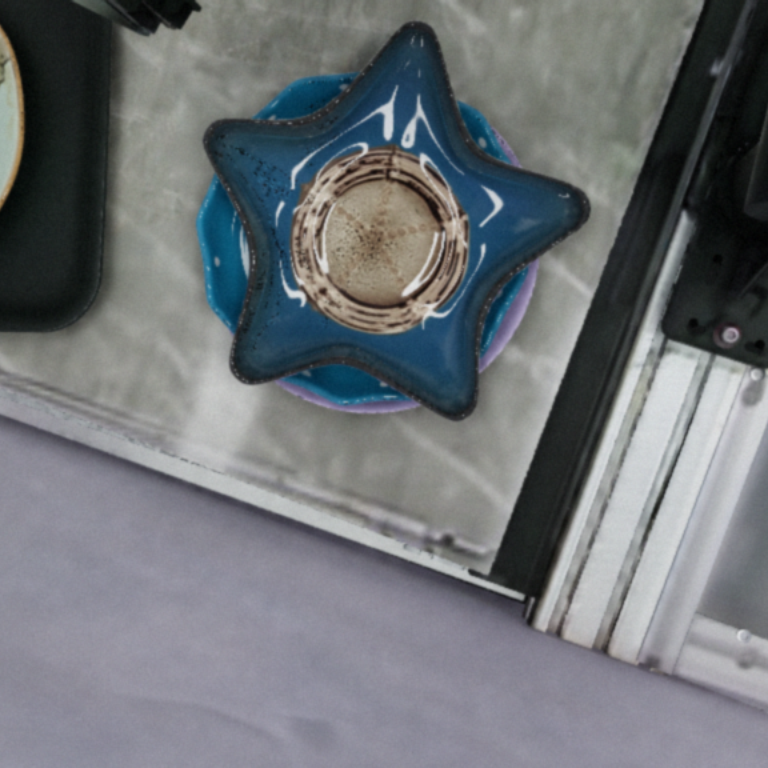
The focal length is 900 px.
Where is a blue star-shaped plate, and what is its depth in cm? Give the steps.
Location: (395, 267)
Edge pixels: (230, 371), (475, 144)
Span in the image = sqrt((475 - 230)^2 + (371 - 144)^2) = 334 px
Real span: about 19.2 cm
Distance = focal length * real span / span in the image = 900 * 19.2 / 334 = 51.7 cm
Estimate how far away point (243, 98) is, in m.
0.580
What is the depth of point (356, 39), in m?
0.570
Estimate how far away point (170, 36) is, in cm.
58.4
